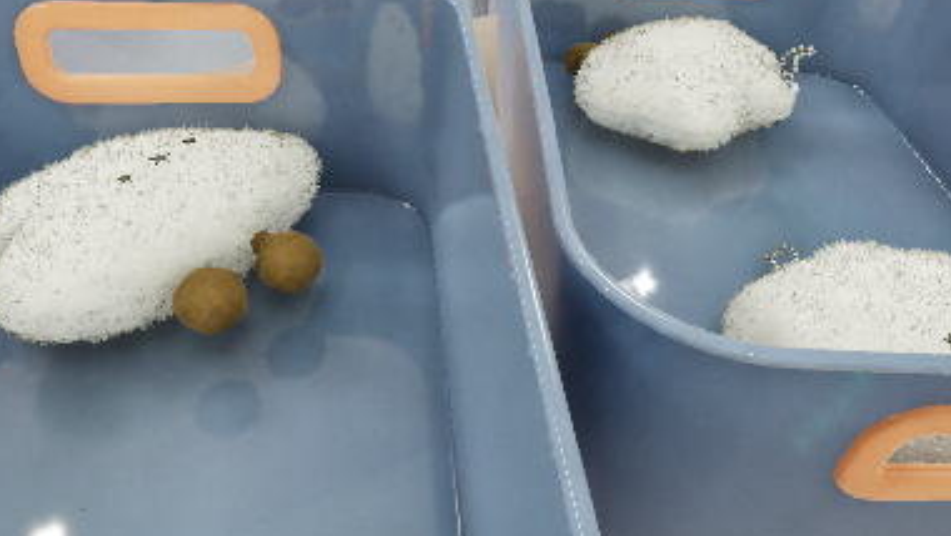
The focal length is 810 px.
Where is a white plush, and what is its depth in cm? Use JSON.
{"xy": [689, 101], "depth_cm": 31.8}
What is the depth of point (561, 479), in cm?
11.7
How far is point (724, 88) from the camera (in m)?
0.324
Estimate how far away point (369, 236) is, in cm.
28.7
